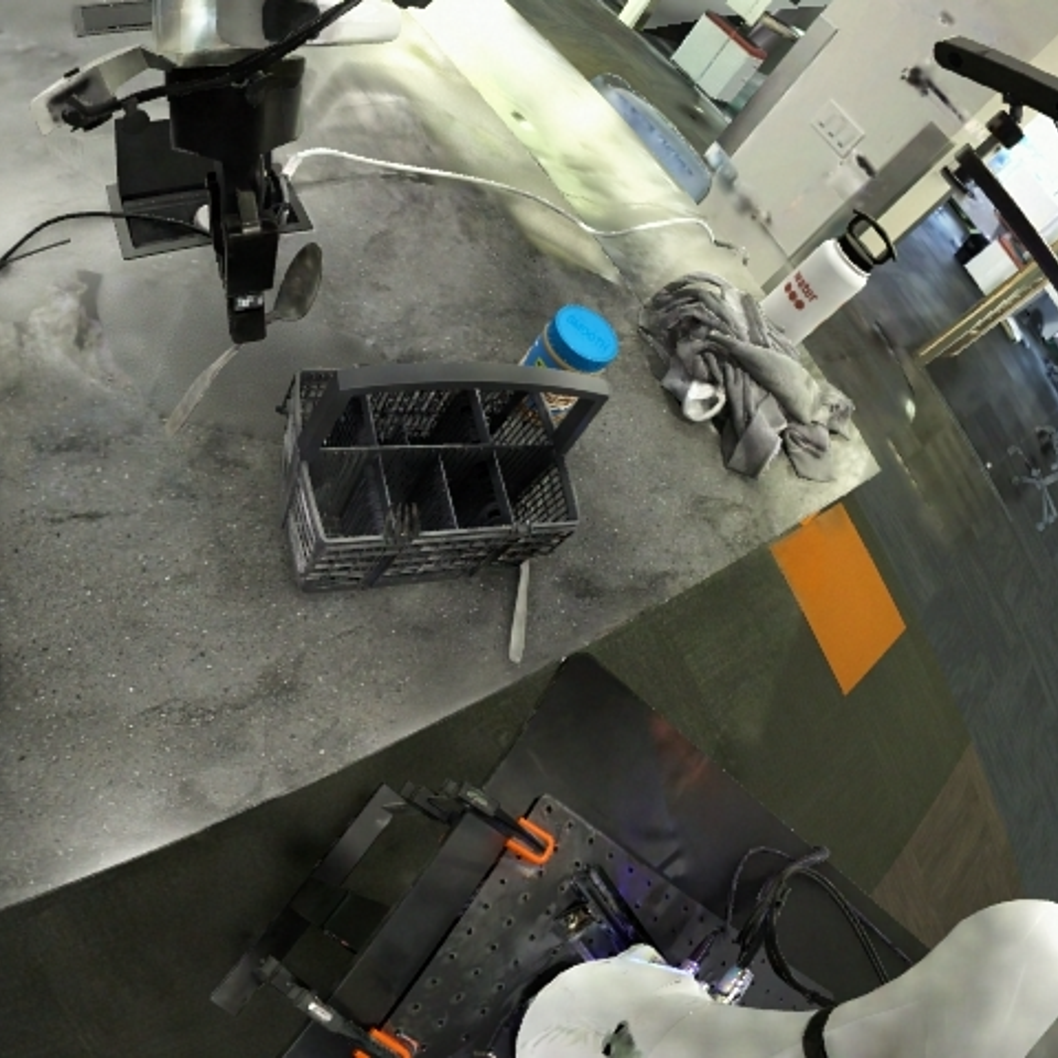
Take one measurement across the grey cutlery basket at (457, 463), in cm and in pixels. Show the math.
Physical size ≈ 24.2 cm
Edges: (280, 481), (570, 470)
Apparent size = √((570 - 280)² + (481 - 470)²) = 290 px
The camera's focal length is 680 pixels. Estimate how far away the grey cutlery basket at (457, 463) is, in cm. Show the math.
Depth = focal length × physical size / apparent size = 680 × 24.2 / 290 = 56.7 cm
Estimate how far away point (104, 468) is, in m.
0.527
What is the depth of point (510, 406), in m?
0.632
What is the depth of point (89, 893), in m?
1.080
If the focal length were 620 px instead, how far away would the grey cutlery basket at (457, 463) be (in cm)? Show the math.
Depth = focal length × physical size / apparent size = 620 × 24.2 / 290 = 51.7 cm
